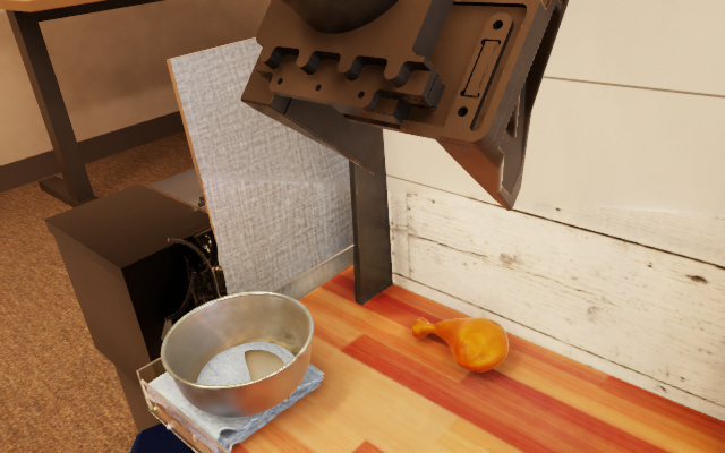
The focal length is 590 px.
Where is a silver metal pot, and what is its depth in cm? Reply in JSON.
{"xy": [231, 318], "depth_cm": 50.5}
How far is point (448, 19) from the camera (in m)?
0.20
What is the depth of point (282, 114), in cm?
25.0
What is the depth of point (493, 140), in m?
0.18
